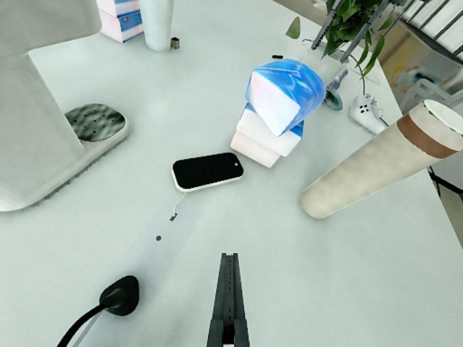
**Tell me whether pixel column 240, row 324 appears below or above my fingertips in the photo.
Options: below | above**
below

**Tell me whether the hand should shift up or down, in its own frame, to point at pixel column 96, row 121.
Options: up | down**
up

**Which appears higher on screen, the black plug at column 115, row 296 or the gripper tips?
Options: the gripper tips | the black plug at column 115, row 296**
the gripper tips

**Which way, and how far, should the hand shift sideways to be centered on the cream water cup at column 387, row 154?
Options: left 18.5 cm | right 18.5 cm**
right 18.5 cm

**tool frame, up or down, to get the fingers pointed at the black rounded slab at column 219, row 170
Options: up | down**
up

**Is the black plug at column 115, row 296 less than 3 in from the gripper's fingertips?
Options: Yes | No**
No

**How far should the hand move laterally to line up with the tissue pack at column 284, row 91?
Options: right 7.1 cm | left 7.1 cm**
right 7.1 cm

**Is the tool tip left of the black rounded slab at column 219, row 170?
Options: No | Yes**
No

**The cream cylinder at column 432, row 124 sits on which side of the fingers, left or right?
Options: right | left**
right

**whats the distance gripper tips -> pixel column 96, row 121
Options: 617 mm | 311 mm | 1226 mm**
311 mm

